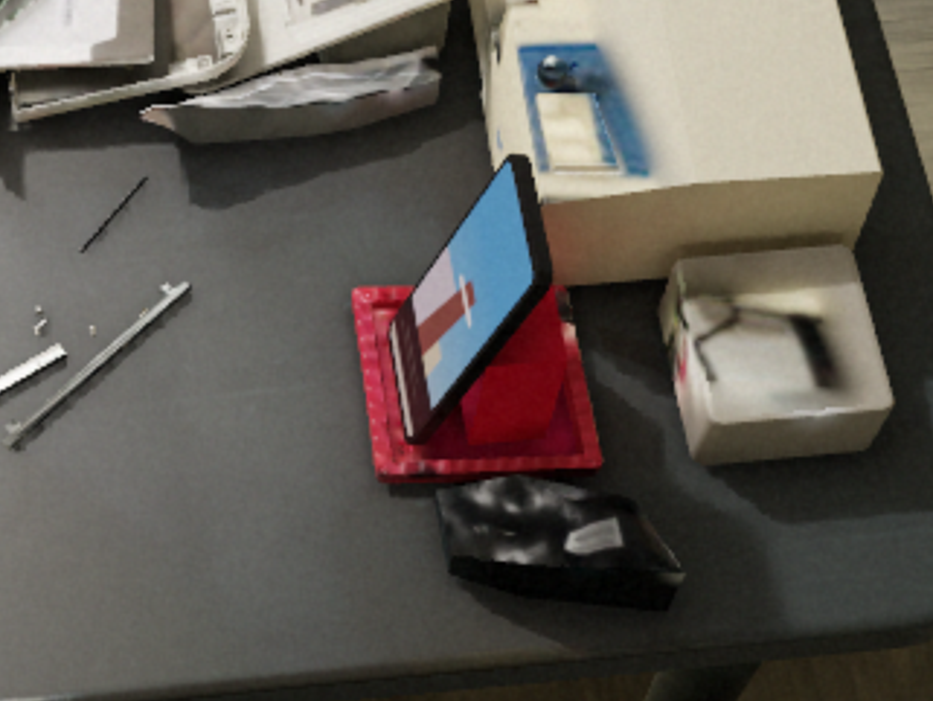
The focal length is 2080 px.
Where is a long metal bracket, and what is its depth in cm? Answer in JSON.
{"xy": [135, 330], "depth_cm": 115.3}
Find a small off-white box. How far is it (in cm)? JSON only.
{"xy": [762, 356], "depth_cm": 109.6}
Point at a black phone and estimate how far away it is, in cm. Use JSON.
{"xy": [507, 242], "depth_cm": 101.2}
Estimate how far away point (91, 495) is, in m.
1.112
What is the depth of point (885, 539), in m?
1.101
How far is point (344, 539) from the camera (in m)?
1.101
